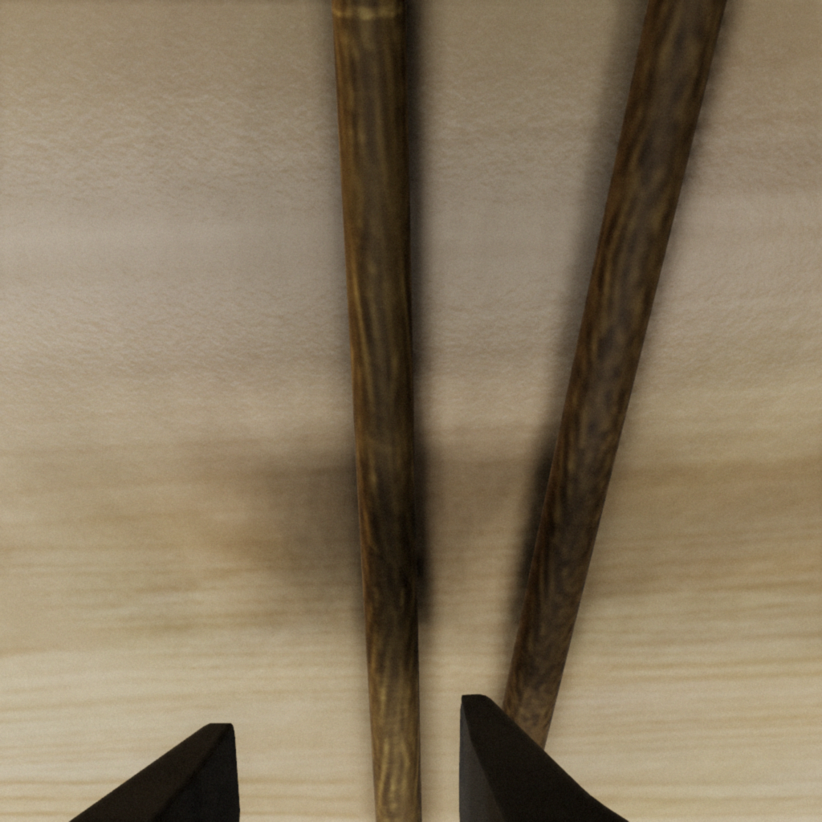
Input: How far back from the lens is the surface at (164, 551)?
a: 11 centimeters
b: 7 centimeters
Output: a
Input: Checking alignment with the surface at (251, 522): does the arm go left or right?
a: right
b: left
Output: b
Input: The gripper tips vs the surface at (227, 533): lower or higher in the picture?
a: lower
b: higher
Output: a
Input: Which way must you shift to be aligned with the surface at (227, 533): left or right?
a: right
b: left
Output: b
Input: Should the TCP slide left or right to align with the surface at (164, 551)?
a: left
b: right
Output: a
